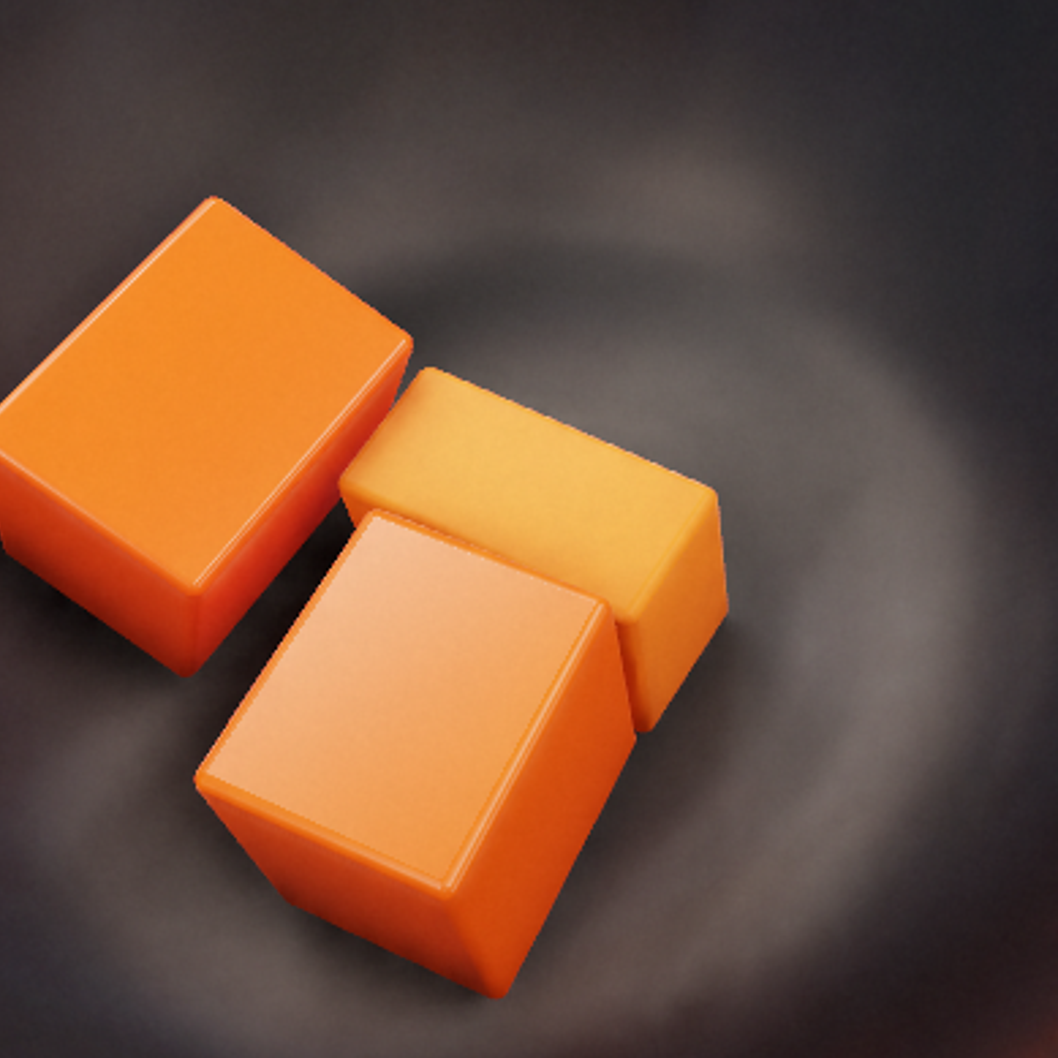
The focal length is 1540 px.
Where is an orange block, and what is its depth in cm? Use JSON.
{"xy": [197, 357], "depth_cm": 15.8}
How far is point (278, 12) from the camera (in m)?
0.196
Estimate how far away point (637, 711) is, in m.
0.169
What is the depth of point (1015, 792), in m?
0.160
